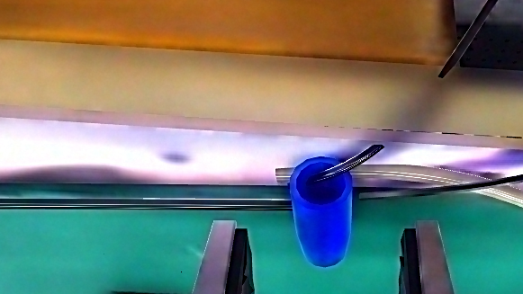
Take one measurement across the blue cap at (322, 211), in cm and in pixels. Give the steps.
Real size ≈ 1.1 cm
Edge pixels: (292, 211), (351, 211)
Size in the image = 351 − 292 = 59 px
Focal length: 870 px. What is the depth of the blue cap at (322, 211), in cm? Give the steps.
Distance = focal length × real size ÷ size in the image = 870 × 1.1 ÷ 59 = 16.2 cm
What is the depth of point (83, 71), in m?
0.153
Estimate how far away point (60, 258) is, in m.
0.195
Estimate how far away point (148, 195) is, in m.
0.170
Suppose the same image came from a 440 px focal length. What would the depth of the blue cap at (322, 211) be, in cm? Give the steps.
Distance = focal length × real size ÷ size in the image = 440 × 1.1 ÷ 59 = 8.2 cm
